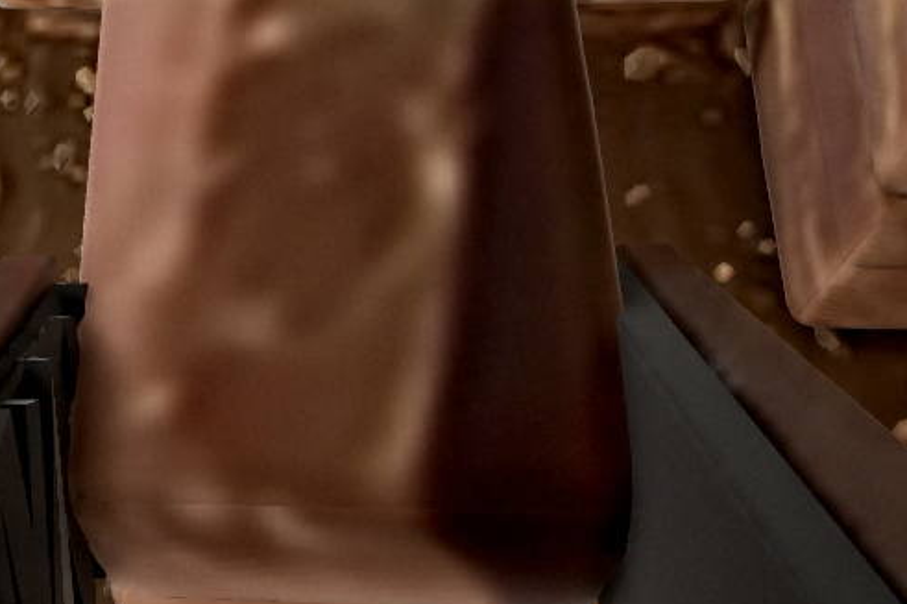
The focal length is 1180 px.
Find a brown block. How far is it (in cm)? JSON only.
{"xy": [364, 394], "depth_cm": 7.1}
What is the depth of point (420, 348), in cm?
7.2
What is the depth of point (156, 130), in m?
0.080
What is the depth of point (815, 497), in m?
0.050
